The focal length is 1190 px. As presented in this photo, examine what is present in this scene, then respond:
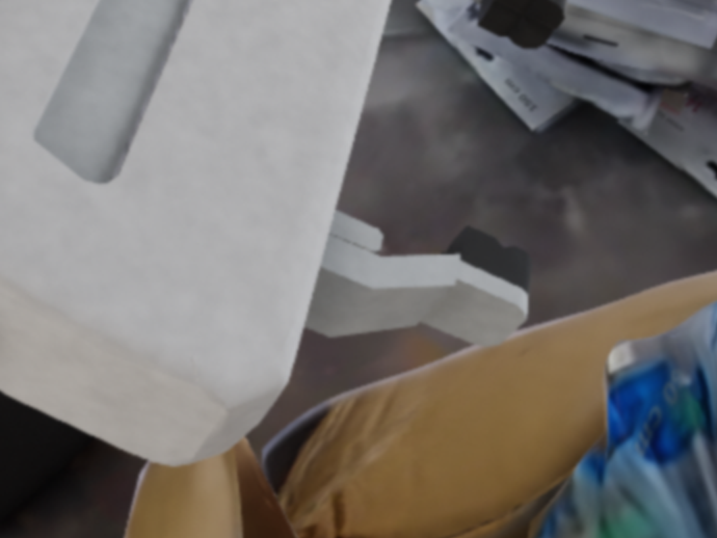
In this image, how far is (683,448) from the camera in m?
0.506

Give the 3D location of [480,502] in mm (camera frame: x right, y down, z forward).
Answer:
(58, 110, 566)

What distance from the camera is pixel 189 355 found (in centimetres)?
19.2

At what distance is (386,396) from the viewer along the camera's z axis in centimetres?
67.3

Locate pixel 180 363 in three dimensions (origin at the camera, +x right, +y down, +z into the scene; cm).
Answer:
(-2.8, 1.5, 19.2)

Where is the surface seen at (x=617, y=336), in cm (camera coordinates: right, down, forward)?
(13.4, 3.5, 61.4)

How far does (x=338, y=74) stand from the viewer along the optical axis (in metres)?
0.236

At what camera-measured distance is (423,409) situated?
647 millimetres

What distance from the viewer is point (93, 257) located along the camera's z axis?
0.194m

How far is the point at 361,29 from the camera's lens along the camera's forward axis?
0.805 ft

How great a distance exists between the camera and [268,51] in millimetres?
232

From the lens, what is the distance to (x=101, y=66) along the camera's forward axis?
0.217 meters
